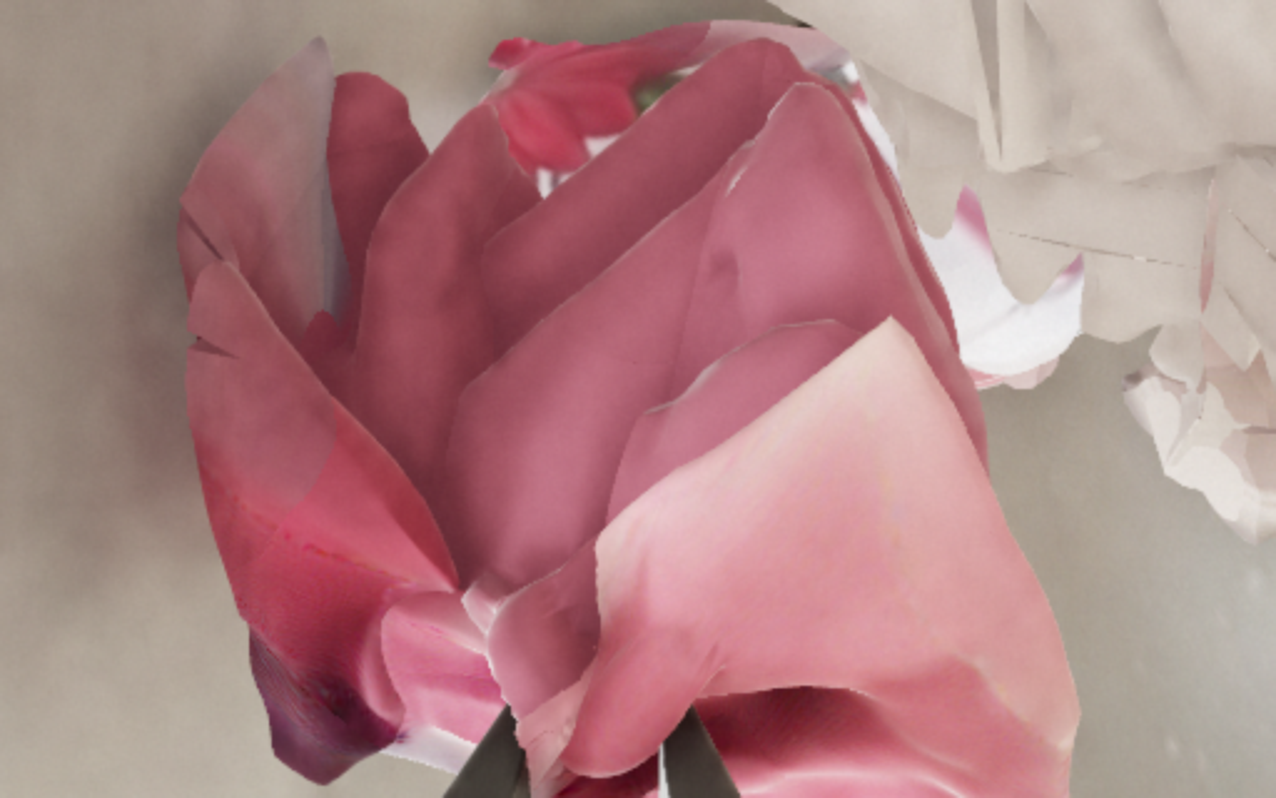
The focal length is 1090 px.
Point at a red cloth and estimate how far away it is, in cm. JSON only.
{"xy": [427, 365], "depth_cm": 14.7}
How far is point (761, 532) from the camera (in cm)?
10.4
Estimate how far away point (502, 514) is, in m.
0.138
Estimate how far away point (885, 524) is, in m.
0.103
